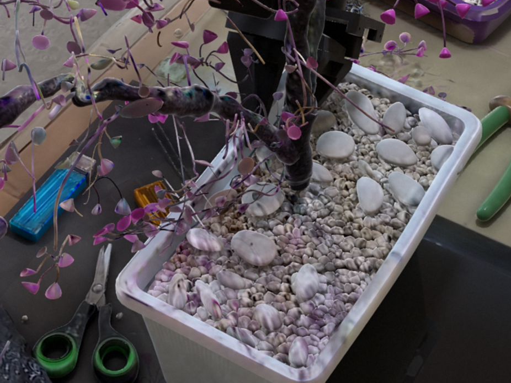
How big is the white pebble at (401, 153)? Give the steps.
Actual size ~ 2.7 cm
Endpoints: (376, 148), (416, 156)
Apparent size = sqrt((416 - 376)**2 + (156 - 148)**2) = 41 px
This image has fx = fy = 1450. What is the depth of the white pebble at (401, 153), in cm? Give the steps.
Depth = focal length * actual size / apparent size = 1450 * 2.7 / 41 = 95.5 cm
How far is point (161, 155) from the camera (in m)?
1.130
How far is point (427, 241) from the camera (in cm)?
108.2
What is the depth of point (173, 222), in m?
0.891
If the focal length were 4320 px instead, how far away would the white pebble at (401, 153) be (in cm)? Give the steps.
Depth = focal length * actual size / apparent size = 4320 * 2.7 / 41 = 284.5 cm
